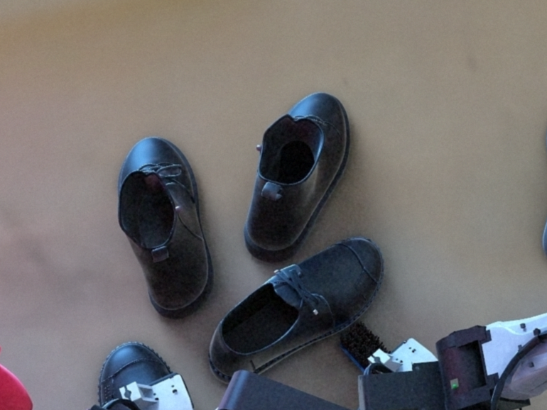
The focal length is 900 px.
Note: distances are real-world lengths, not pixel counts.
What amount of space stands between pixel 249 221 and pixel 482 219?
0.308m

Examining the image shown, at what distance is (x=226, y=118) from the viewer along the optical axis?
4.077 feet

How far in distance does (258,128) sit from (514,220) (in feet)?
1.196

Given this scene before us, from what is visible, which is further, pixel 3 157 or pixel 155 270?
pixel 3 157

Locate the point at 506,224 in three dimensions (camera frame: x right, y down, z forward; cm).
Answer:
(30.2, 2.5, 115.7)

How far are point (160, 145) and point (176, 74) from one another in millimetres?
147

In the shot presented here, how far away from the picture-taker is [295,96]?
125.6 cm

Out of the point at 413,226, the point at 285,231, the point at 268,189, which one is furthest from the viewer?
the point at 413,226

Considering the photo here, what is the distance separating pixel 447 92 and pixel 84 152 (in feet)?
1.667

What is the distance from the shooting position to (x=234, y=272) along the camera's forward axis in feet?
3.736

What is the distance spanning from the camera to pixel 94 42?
4.290 ft

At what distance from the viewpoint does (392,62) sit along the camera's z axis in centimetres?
127.7

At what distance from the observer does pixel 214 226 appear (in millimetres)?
1169

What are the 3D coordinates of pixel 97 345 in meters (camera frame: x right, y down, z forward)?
(-0.215, 0.172, 1.101)

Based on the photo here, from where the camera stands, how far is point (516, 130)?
122.1 centimetres

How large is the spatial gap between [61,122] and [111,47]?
0.138m

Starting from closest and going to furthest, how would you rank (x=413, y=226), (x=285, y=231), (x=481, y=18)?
(x=285, y=231) < (x=413, y=226) < (x=481, y=18)

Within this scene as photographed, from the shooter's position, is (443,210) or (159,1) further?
(159,1)

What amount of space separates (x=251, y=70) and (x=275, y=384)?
80.4 centimetres

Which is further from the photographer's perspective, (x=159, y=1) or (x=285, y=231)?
(x=159, y=1)

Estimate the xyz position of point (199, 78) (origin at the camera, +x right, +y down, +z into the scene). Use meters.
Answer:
(-0.104, -0.179, 1.274)

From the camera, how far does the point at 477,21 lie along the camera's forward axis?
1305 millimetres

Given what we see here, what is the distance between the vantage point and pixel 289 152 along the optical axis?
119.3 centimetres
